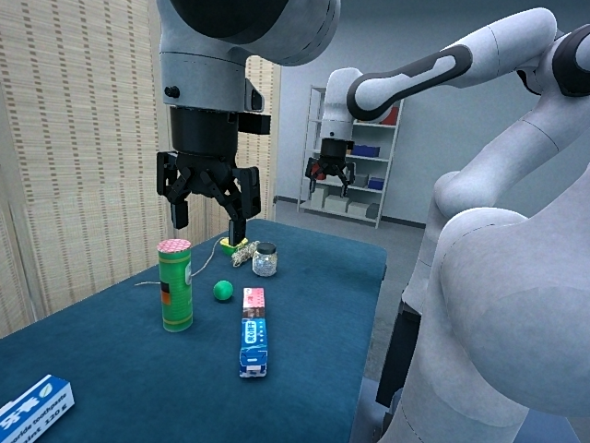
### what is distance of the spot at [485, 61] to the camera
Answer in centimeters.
55.9 cm from the camera.

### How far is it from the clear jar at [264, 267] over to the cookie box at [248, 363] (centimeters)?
Just about 36.6 cm.

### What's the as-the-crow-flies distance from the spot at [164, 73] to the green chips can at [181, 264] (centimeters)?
They're about 40.4 cm apart.

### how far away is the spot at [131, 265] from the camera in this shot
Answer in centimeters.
Its depth is about 108.8 cm.

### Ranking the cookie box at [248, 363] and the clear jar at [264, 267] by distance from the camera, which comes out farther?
I'd go with the clear jar.

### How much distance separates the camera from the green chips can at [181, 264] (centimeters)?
The green chips can at [181, 264] sits about 57.1 cm away.

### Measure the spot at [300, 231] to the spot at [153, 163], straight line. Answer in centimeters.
Looks like 70.1 cm.

